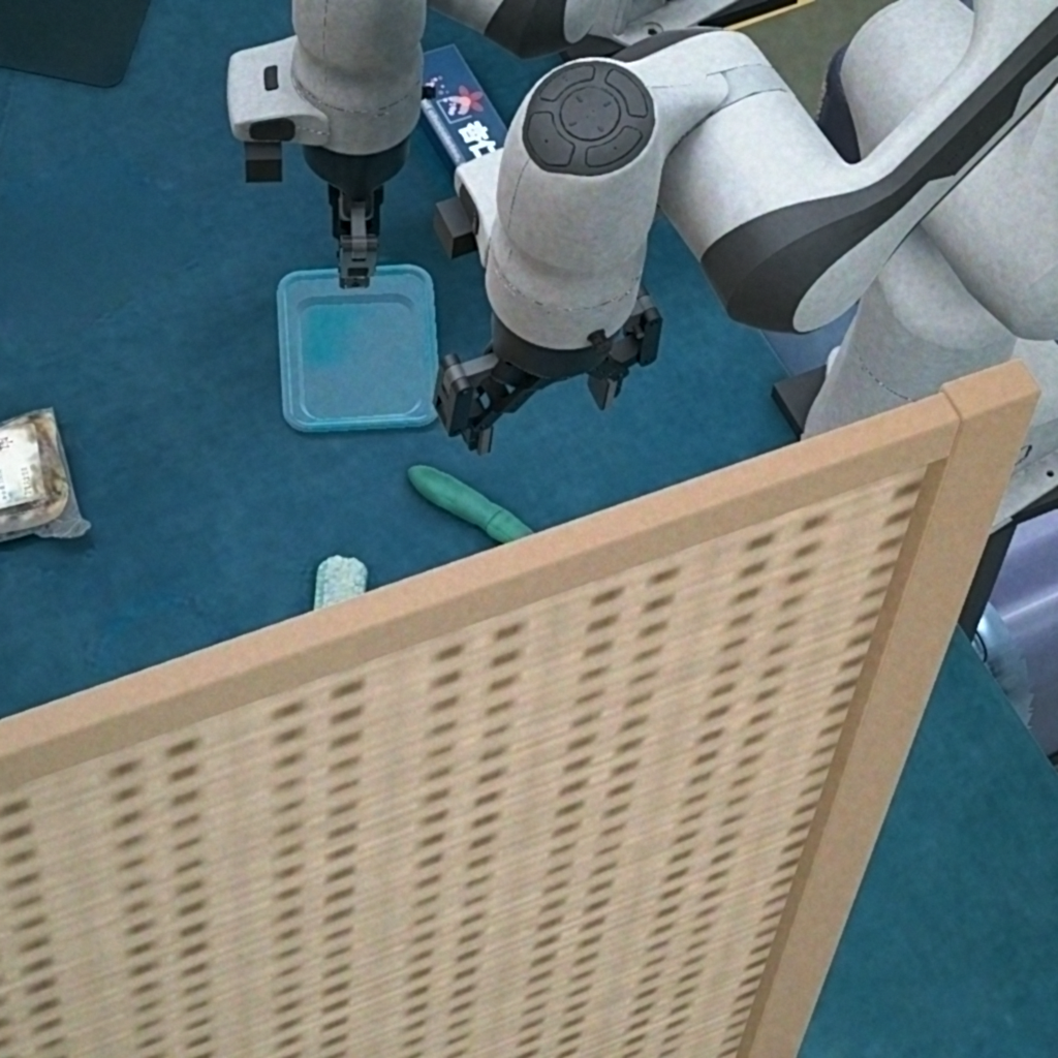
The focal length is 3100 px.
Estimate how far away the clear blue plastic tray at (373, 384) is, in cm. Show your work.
Real size ~ 11.5 cm
Edges: (280, 352), (436, 344)
Size in pixels = sqrt((436 - 280)**2 + (352 - 344)**2) = 156 px
Depth = focal length * real size / size in pixels = 3100 * 11.5 / 156 = 228.5 cm
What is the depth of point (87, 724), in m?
1.018
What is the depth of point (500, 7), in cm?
202.9
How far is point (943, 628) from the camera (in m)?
1.255
